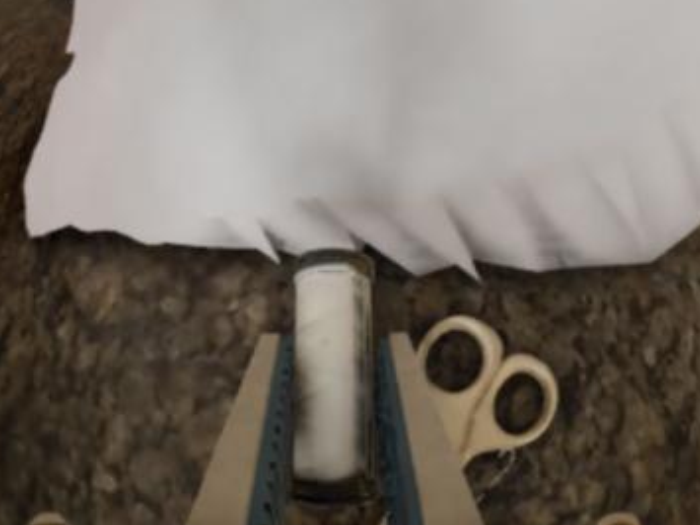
how much do we translate the arm in the plane normal to the approach direction to target the beige handled scissors seen at 466,429
45 mm right and 41 mm down in the gripper's frame.
please estimate depth for the beige handled scissors seen at 466,429
It's about 132 mm away.
